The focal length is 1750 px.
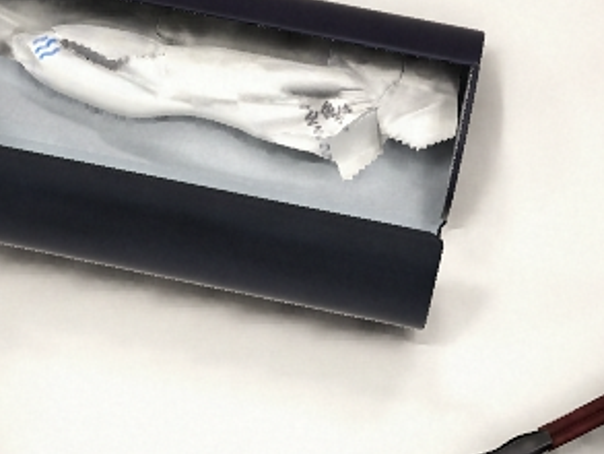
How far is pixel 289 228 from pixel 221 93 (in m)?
0.070

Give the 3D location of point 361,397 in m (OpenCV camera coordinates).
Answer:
(0.017, 0.048, 0.494)

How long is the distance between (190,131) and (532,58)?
0.340 ft

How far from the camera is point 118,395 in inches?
19.46

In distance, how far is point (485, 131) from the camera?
516 mm

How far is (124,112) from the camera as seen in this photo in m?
0.512

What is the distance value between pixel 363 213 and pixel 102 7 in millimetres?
99

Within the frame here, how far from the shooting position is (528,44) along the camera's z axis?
0.524 metres

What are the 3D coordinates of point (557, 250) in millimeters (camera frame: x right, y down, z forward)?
(74, 7, 506)

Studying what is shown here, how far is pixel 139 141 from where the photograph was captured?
513mm

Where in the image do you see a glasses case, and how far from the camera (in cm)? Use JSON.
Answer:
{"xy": [279, 246], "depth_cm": 45.7}

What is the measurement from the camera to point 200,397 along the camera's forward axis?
494mm

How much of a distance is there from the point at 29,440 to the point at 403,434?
105 millimetres

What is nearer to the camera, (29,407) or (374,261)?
(374,261)

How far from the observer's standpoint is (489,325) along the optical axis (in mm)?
500

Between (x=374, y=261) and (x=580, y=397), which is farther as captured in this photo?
(x=580, y=397)

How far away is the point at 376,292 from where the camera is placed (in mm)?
464
